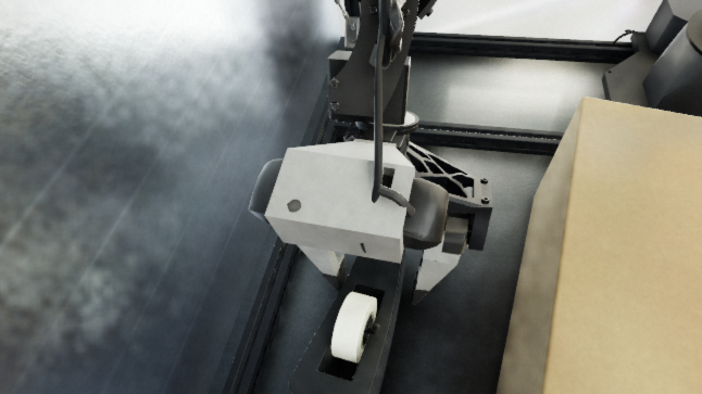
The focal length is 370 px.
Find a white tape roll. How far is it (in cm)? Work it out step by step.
Location: (359, 325)
Endpoints: (345, 359), (364, 295)
Size in the image = sqrt((364 - 345)^2 + (359 - 295)^2) = 67 px
True size ≈ 4.8 cm
Depth = focal length * true size / size in the image = 370 * 4.8 / 67 = 26.5 cm
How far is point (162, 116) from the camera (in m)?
0.224
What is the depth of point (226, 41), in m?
0.278
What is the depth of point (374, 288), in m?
0.307
